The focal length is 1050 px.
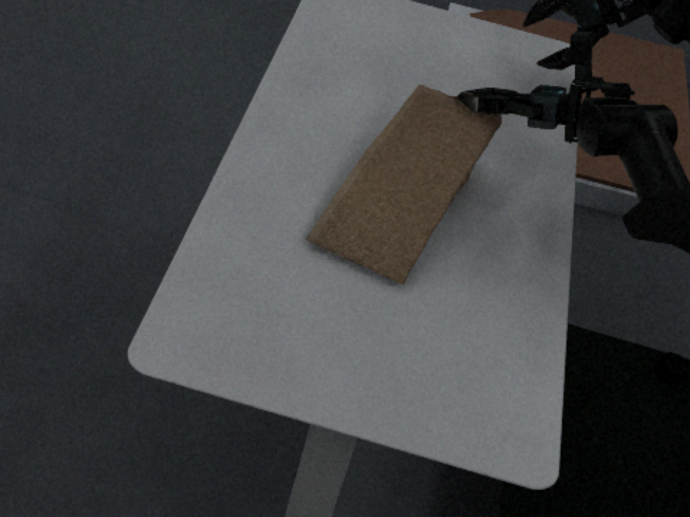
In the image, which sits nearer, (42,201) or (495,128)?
(495,128)

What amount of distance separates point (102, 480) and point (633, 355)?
115.8 cm

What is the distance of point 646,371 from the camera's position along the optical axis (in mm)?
2248

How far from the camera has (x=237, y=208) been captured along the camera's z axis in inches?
65.22

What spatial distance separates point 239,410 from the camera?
2364 mm

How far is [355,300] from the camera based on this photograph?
5.108ft

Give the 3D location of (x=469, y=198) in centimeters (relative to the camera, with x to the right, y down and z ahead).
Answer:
(21.2, -10.2, 179.2)

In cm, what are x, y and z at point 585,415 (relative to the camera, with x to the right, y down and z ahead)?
(48.3, 31.6, 212.0)

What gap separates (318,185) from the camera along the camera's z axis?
1.74 metres

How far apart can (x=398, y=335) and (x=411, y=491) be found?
0.87 meters

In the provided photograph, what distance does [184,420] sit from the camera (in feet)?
7.59

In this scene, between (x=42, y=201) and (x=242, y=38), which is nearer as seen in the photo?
(x=42, y=201)

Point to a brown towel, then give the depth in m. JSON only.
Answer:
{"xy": [411, 183], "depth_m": 1.666}

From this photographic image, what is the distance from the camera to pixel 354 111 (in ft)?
6.29

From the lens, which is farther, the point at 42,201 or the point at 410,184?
the point at 42,201

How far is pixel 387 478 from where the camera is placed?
7.553 ft

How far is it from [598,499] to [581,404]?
0.23m

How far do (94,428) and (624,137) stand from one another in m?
1.29
